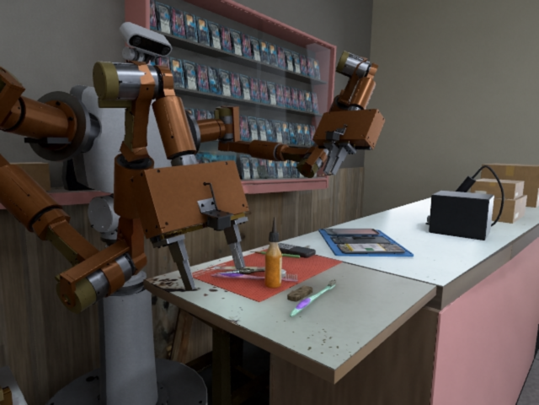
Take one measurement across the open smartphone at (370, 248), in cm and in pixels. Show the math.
Actual span ≈ 16.3 cm
Edge pixels: (338, 248), (401, 248)
Span in pixels = 401 - 338 = 63 px
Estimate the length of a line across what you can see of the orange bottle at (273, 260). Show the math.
Actual span ≈ 10.5 cm
Edge pixels: (272, 288), (274, 233)
Span in pixels = √((274 - 272)² + (288 - 233)²) = 55 px
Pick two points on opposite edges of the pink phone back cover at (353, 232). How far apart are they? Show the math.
Actual span ≈ 16.0 cm
Edge pixels: (326, 232), (377, 232)
Span in pixels = 377 - 326 = 51 px
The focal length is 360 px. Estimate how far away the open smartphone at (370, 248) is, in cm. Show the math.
Distance from the camera = focal length × actual span / span in pixels = 360 × 16.3 / 63 = 93.1 cm
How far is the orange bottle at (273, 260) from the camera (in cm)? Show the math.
Distance from the camera = focal length × actual span / span in pixels = 360 × 10.5 / 55 = 68.7 cm
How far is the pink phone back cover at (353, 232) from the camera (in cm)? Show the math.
Distance from the camera = focal length × actual span / span in pixels = 360 × 16.0 / 51 = 112.9 cm
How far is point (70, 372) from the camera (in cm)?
152.5
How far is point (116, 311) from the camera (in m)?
1.10
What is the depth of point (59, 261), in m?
1.44
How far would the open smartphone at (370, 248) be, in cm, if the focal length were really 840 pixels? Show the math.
Distance from the camera = focal length × actual span / span in pixels = 840 × 16.3 / 63 = 217.3 cm
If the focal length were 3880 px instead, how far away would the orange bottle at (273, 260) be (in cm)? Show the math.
Distance from the camera = focal length × actual span / span in pixels = 3880 × 10.5 / 55 = 740.7 cm
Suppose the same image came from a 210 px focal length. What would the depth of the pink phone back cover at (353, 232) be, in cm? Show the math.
Distance from the camera = focal length × actual span / span in pixels = 210 × 16.0 / 51 = 65.9 cm
